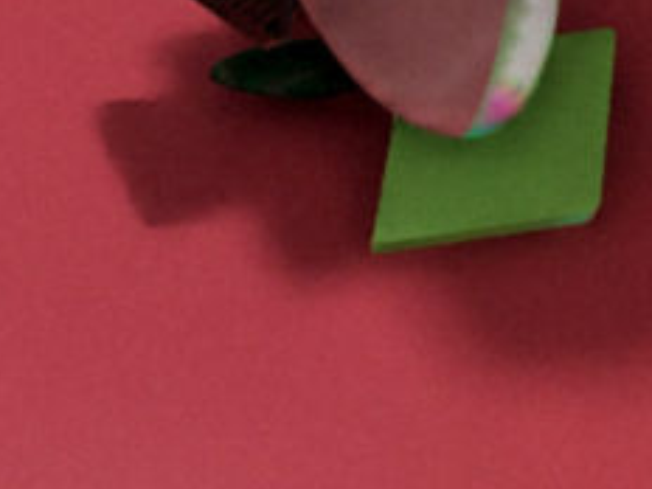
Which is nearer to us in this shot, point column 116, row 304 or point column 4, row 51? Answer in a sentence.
Of point column 116, row 304 and point column 4, row 51, the lower depth value goes to point column 116, row 304.
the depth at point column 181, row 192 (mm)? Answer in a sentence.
The distance from the camera to point column 181, row 192 is 171 mm.
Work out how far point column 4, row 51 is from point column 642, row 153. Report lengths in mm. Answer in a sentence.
Measured point to point, point column 4, row 51 and point column 642, row 153 are 112 mm apart.
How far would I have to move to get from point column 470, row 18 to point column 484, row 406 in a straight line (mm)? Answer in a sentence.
Measured in 3D, the distance from point column 470, row 18 to point column 484, row 406 is 61 mm.
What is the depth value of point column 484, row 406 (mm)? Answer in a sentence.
Point column 484, row 406 lies at roughly 151 mm from the camera.
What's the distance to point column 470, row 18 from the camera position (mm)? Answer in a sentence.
The picture puts point column 470, row 18 at a depth of 172 mm.
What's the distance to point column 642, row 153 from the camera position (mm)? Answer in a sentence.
The z-distance from the camera to point column 642, row 153 is 186 mm.
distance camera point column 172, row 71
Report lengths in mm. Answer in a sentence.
Point column 172, row 71 appears at a camera distance of 189 mm.
